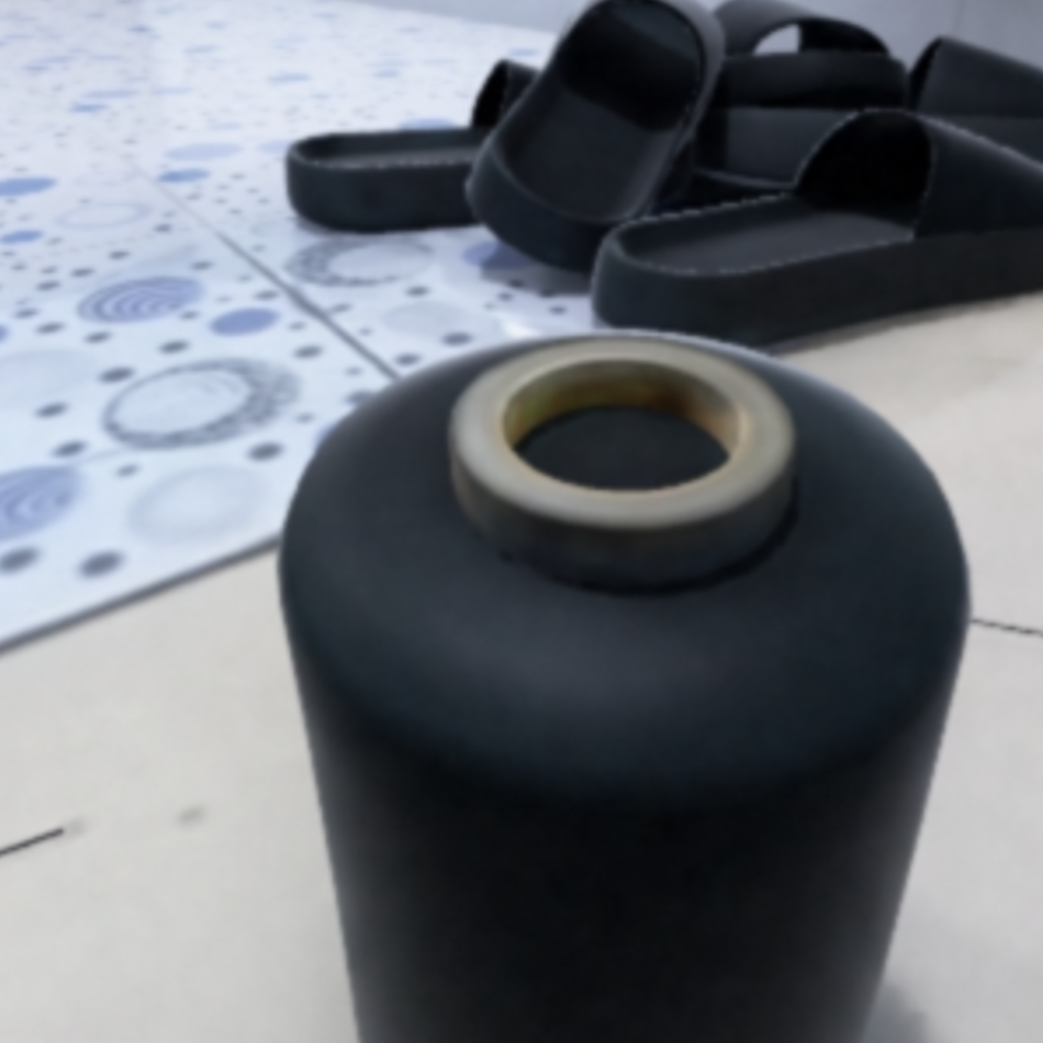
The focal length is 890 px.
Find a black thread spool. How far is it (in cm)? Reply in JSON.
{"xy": [701, 691], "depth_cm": 7.4}
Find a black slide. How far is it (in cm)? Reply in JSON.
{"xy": [568, 145], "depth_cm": 42.7}
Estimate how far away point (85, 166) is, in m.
0.62
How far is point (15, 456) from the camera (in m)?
0.29
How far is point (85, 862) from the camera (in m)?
0.16
